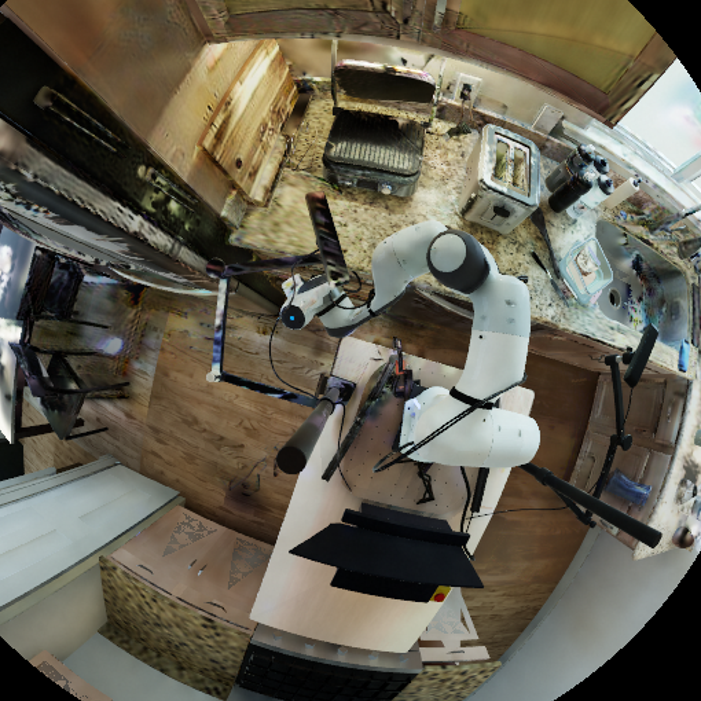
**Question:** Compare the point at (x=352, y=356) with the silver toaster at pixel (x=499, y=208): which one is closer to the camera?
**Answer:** silver toaster at pixel (x=499, y=208)

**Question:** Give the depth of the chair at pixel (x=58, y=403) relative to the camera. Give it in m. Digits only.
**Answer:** 1.309

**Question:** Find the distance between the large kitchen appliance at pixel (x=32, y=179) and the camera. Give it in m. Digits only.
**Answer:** 0.214

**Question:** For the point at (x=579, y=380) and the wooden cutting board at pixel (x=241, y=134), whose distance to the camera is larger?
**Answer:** point at (x=579, y=380)

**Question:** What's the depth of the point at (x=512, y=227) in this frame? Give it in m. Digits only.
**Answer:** 0.763

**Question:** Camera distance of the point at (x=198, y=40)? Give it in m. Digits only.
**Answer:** 0.349

